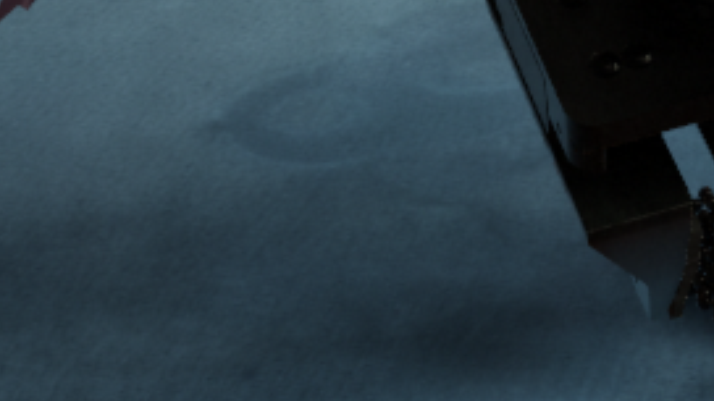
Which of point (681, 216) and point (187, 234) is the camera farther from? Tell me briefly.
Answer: It would be point (187, 234).
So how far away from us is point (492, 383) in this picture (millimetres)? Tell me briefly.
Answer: Close to 456 mm.
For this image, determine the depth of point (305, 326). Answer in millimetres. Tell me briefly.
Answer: Approximately 491 mm.
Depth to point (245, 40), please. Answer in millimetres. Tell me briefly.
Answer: Point (245, 40) sits about 642 mm away.
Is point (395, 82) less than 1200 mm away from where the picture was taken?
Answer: yes
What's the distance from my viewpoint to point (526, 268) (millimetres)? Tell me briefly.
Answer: Its depth is about 496 mm.
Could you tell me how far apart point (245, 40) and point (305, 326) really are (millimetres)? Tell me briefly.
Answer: approx 174 mm
